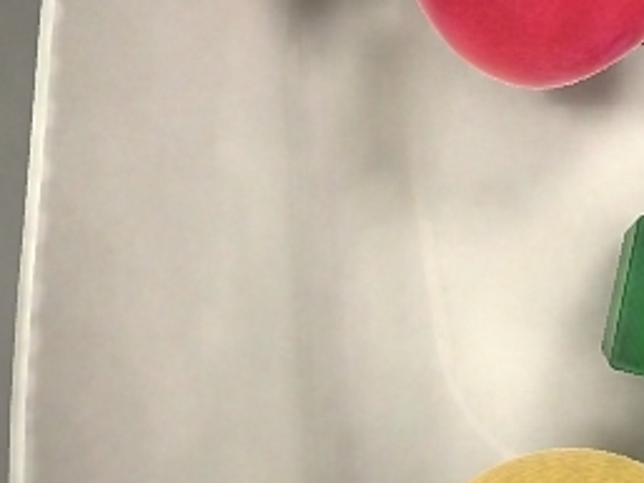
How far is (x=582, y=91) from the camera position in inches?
7.68

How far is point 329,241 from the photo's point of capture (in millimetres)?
219

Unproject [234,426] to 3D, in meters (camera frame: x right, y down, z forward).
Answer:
(-0.016, 0.042, 0.179)

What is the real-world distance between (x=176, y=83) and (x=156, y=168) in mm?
23

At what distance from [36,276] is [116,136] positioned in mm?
33

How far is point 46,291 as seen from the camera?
14.1cm

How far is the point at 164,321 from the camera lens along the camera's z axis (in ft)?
0.54

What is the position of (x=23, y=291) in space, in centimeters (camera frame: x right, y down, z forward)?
(-4.7, 0.7, 13.9)

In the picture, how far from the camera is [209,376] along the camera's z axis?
0.568ft

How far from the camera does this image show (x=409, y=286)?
0.687 ft

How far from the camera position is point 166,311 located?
16.4 centimetres

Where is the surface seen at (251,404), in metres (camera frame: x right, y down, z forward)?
(-0.013, 0.039, 0.186)

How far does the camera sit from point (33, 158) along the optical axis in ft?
0.47

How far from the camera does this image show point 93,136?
15.2 centimetres
